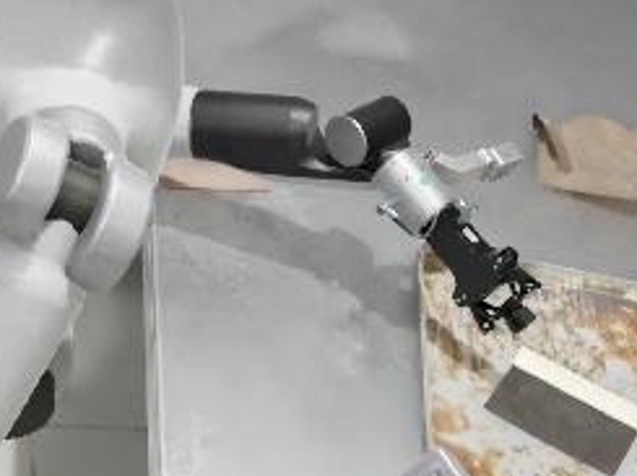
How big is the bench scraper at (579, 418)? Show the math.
Real span ≈ 14.6 cm
Endpoints: (502, 378), (631, 445)
Span in pixels = √((631 - 502)² + (445 - 378)²) = 145 px
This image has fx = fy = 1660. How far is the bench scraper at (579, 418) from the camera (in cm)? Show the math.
Depth = focal length × real span / span in pixels = 1660 × 14.6 / 145 = 167.1 cm
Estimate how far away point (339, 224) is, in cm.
195.7
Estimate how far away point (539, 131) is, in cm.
216.5
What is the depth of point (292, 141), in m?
1.792
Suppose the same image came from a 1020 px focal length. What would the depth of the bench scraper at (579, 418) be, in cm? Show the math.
Depth = focal length × real span / span in pixels = 1020 × 14.6 / 145 = 102.7 cm
